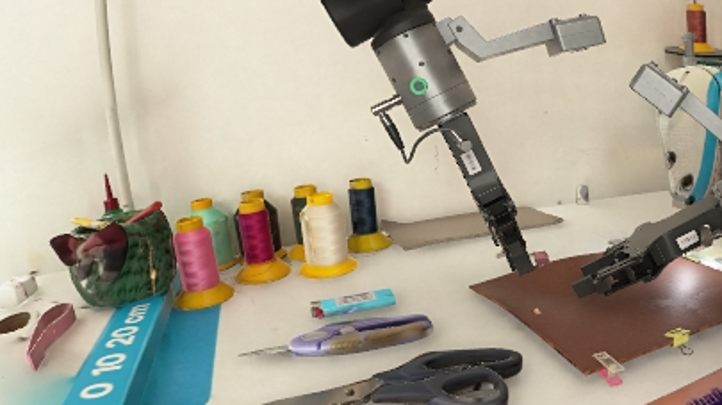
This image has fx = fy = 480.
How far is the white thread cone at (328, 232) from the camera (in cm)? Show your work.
True size ≈ 9.6 cm
Edges: (328, 193), (328, 278)
Size in pixels = 278 − 193 = 85 px
Distance = focal length × true size ÷ size in pixels = 480 × 9.6 ÷ 85 = 54.2 cm
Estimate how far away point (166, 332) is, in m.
0.431
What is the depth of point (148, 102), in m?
0.564
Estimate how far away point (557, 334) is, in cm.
34.8
